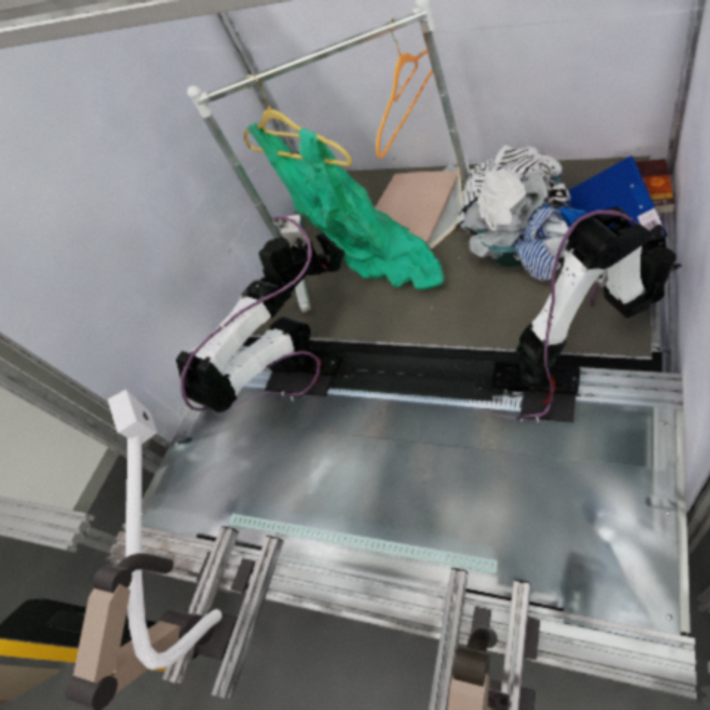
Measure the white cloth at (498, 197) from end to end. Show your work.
True size ≈ 15.6 cm
Opposite edges: (486, 221), (513, 171)
Apparent size = sqrt((513 - 486)^2 + (221 - 171)^2) = 57 px
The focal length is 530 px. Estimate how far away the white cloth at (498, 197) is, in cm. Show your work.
Distance from the camera = focal length * true size / apparent size = 530 * 15.6 / 57 = 145.1 cm
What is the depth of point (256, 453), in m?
1.305
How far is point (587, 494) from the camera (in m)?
1.072
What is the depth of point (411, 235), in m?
1.500
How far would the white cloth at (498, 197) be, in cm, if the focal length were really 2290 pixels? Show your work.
Distance from the camera = focal length * true size / apparent size = 2290 * 15.6 / 57 = 626.7 cm
